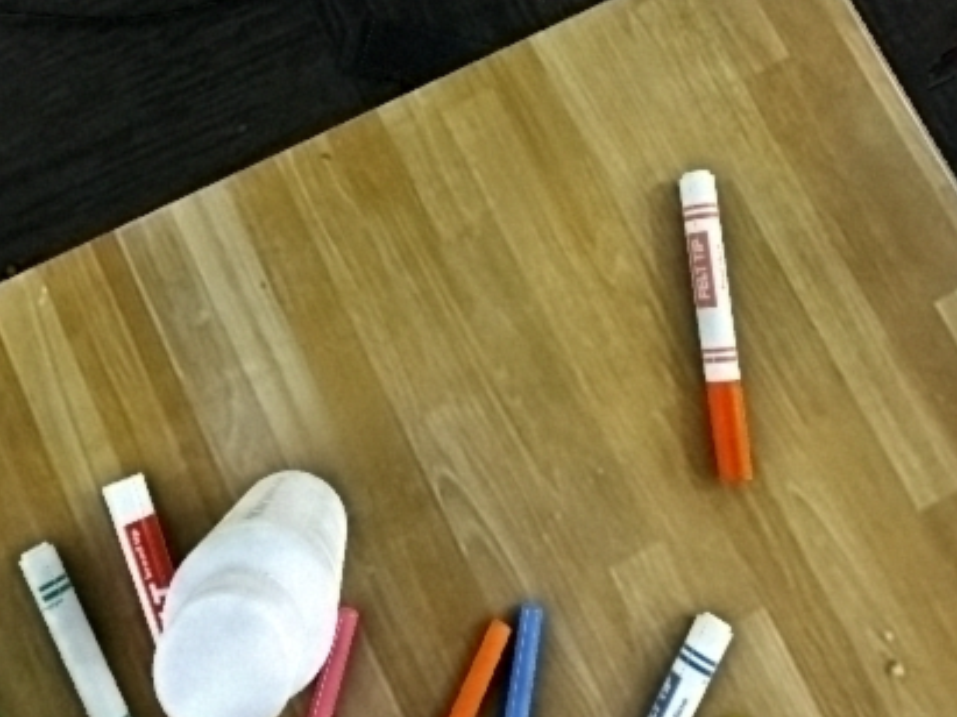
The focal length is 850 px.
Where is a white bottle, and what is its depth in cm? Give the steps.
Location: (285, 517)
Edges: (207, 534), (337, 606)
Size in pixels = sqrt((337 - 207)**2 + (606 - 534)**2) = 149 px
Actual size ~ 4.4 cm
Distance = focal length * actual size / size in pixels = 850 * 4.4 / 149 = 25.1 cm
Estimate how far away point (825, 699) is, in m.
0.366
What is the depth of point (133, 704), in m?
0.367
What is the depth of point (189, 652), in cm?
19.9
